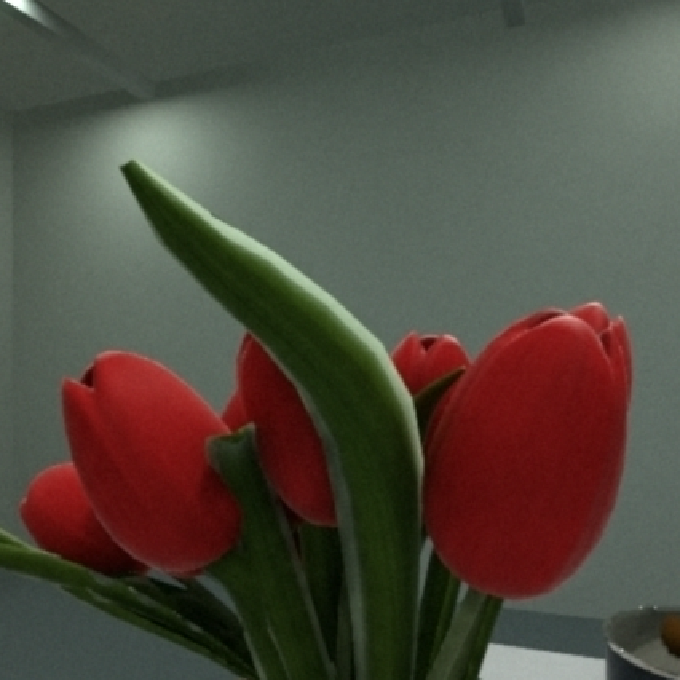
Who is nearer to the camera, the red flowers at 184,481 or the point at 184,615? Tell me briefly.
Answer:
Closer: the red flowers at 184,481
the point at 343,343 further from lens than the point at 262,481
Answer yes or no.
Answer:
no
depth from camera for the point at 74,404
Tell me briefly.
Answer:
About 12.5 cm from the camera.
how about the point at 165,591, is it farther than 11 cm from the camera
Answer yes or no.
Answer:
yes
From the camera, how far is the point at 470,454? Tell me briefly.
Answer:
Somewhere near 9.8 cm.
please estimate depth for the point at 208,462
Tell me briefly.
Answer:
12.7 cm or so.
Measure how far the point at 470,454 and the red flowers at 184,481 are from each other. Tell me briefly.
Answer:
Estimated: 5.8 cm.
